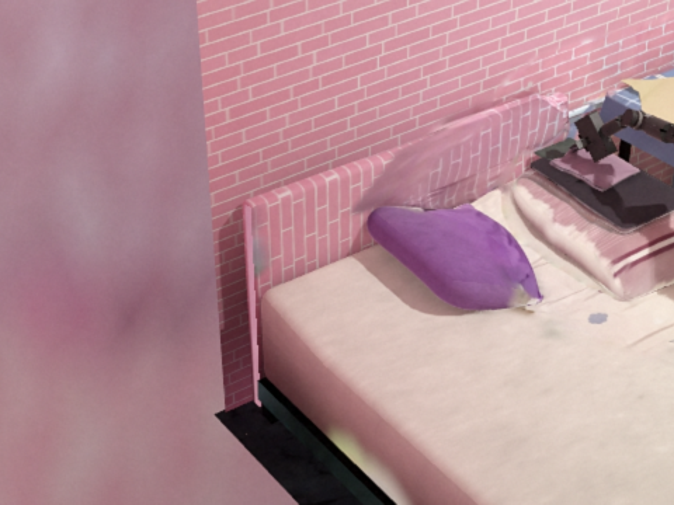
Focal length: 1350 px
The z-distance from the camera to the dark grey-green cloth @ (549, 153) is 4.76 m.
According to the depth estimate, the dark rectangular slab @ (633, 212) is 4.47 m from the camera.
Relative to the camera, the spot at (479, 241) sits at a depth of 4.37 m.
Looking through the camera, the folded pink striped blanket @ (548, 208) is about 4.56 m away.
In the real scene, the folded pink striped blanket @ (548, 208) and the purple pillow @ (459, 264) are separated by 0.48 m, point to point.
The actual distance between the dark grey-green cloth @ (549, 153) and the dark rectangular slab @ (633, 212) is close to 0.43 m.
